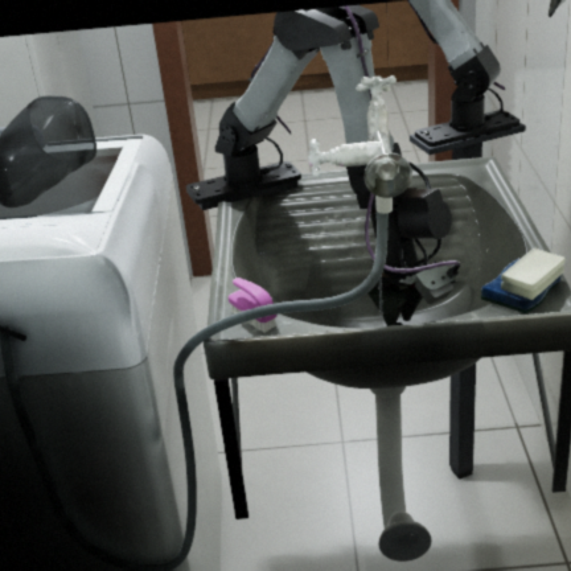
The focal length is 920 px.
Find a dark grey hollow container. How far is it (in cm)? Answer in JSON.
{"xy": [15, 164], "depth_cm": 135.6}
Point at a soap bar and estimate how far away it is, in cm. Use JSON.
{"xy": [524, 275], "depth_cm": 125.5}
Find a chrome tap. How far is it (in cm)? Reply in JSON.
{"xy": [382, 161], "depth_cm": 110.6}
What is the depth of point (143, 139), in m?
1.73
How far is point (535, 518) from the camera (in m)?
2.10
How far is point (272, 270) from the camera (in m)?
1.59
